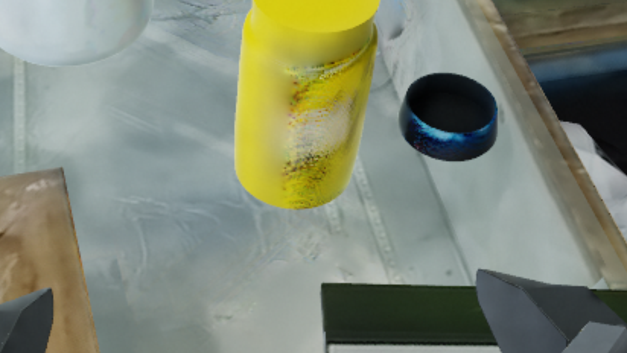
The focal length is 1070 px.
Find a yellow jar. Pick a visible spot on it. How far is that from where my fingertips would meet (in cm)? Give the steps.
Where the fingertips would meet: pixel (264, 281), depth ~ 23.5 cm
Yellow jar: pixel (288, 58), depth ~ 44.1 cm
Ahead = object depth - fingertip depth = 44.1 - 23.5 = 20.6 cm
Right of the fingertips ~ 1.3 cm
Down from the fingertips ~ -5.3 cm
Distance = sqrt(ahead**2 + right**2 + down**2) = sqrt(20.6**2 + 1.3**2 + (-5.3)**2) = 21.3 cm
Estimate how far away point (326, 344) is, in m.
0.431
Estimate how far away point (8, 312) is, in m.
0.190
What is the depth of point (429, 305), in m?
0.452
